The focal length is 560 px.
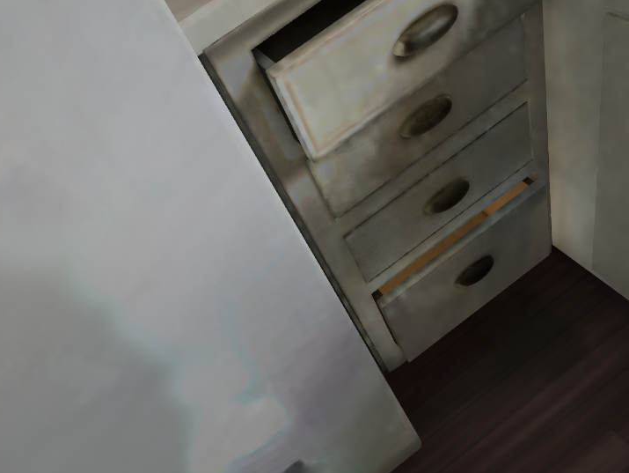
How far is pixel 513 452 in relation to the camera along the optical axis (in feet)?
3.495

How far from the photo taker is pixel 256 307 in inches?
21.32

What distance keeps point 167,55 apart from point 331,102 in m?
0.266

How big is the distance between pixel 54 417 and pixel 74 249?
0.595 ft

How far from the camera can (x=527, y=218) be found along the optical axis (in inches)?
39.06

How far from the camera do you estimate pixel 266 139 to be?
629mm

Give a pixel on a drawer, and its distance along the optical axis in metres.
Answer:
(495,161), 0.894 metres

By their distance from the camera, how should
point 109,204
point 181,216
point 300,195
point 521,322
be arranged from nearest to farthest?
point 109,204 → point 181,216 → point 300,195 → point 521,322

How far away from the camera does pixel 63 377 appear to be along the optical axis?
1.522ft

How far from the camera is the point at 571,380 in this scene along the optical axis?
3.618ft

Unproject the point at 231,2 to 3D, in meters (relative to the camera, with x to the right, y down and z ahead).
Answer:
(-0.077, -0.220, 0.511)

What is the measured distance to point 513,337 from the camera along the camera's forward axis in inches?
46.47

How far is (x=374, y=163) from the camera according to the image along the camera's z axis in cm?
75.2

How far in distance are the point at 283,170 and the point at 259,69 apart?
139 millimetres

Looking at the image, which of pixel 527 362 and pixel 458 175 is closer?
pixel 458 175

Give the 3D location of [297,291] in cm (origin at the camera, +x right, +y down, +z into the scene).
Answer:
(-1.7, 5.4, 56.0)

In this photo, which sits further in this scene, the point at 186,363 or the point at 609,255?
the point at 609,255

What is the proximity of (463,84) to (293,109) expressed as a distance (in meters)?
0.295
